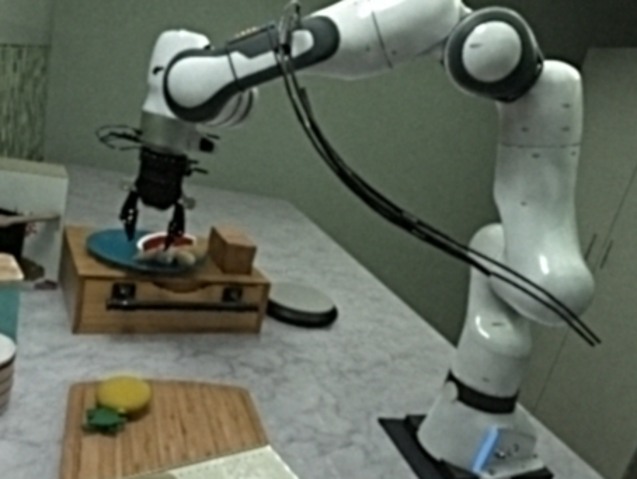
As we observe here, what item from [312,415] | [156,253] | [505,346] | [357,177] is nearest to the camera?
[357,177]

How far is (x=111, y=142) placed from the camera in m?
2.516

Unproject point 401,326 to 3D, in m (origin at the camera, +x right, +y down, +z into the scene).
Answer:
(0.232, 0.244, 1.511)

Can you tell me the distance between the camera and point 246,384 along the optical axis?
1.016m

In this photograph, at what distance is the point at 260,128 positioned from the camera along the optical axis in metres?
2.726

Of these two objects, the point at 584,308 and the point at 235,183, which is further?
the point at 235,183

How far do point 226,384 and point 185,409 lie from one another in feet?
0.448

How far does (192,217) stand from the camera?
6.900ft

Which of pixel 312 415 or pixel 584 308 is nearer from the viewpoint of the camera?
pixel 584 308

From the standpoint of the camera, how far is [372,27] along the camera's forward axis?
75.2 centimetres

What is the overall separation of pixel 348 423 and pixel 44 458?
0.502 metres

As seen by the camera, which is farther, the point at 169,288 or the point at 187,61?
the point at 169,288

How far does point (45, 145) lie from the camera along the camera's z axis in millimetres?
2428

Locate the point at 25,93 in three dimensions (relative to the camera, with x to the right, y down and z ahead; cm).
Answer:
(-93.5, -46.4, 175.0)

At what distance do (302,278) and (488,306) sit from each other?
88.7 centimetres

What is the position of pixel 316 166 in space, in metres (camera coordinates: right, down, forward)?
(-0.013, -0.378, 2.885)

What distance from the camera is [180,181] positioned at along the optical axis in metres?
0.913

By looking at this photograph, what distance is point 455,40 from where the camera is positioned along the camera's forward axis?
70.4 centimetres

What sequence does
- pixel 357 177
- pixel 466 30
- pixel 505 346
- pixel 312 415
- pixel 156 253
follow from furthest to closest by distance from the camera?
pixel 156 253 → pixel 312 415 → pixel 505 346 → pixel 466 30 → pixel 357 177

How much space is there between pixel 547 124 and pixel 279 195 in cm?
218.4

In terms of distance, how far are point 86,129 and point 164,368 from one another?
180.7 centimetres

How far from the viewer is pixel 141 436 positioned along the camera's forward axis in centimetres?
77.9

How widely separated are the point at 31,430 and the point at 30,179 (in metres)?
0.557
